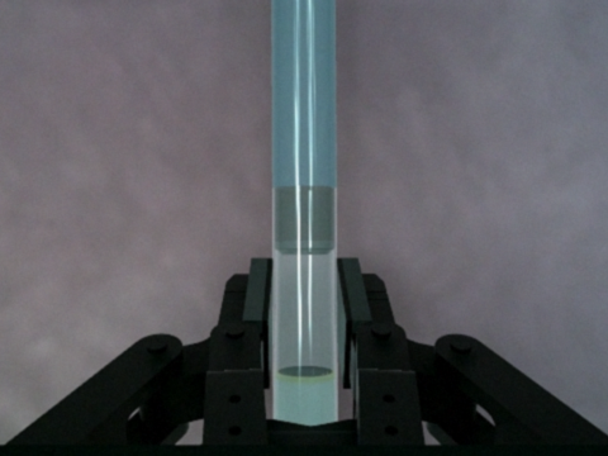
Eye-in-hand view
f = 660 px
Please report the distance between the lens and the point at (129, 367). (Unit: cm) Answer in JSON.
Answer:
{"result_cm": 14.8}
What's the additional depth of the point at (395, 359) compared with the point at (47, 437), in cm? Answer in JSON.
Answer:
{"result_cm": 2.4}
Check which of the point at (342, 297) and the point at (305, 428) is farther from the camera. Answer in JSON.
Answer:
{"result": "point at (342, 297)"}
